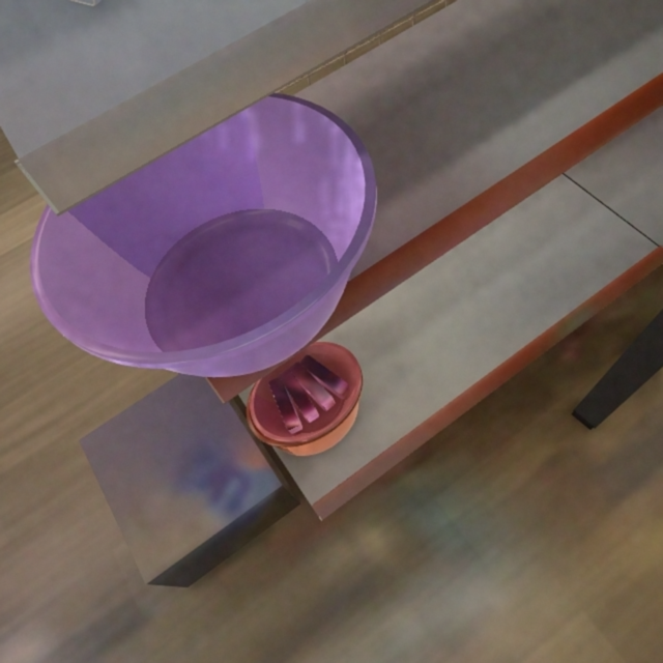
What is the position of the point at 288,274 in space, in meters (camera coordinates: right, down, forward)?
(-0.047, -0.063, 0.585)

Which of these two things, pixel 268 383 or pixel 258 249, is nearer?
pixel 258 249

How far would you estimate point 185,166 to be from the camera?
0.587m

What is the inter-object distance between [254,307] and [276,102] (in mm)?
207

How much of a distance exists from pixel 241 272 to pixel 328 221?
0.113 m

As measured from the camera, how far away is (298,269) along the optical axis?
23.04 inches

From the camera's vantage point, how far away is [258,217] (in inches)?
24.62

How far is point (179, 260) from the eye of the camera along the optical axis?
0.617 m

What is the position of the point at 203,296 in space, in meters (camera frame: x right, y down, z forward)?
(-0.141, -0.038, 0.587)

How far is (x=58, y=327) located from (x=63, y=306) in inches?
1.46

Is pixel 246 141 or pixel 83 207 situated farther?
pixel 246 141

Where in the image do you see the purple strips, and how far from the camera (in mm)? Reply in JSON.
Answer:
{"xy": [314, 376], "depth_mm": 934}

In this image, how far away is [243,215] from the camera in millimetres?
628

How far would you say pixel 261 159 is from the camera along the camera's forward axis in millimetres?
585

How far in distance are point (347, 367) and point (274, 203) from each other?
411mm

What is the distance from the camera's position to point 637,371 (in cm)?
84.2

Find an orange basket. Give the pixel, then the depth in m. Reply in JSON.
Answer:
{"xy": [316, 448], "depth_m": 0.955}

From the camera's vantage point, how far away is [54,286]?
465 mm
